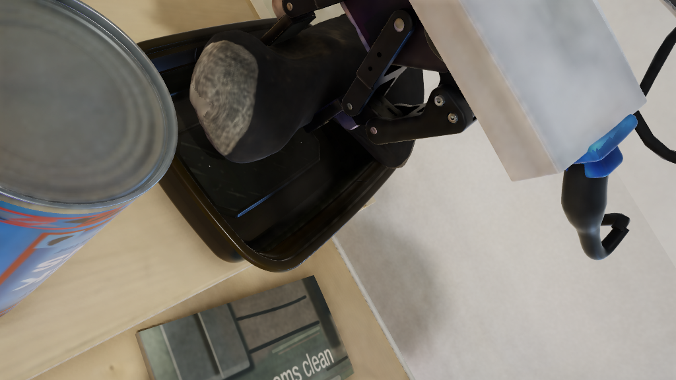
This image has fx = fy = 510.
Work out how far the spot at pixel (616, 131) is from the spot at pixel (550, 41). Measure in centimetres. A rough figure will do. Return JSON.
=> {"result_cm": 3}
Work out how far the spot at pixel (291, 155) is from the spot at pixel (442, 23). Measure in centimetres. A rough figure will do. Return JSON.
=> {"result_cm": 27}
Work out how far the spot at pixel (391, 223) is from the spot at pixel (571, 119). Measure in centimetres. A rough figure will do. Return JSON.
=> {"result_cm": 42}
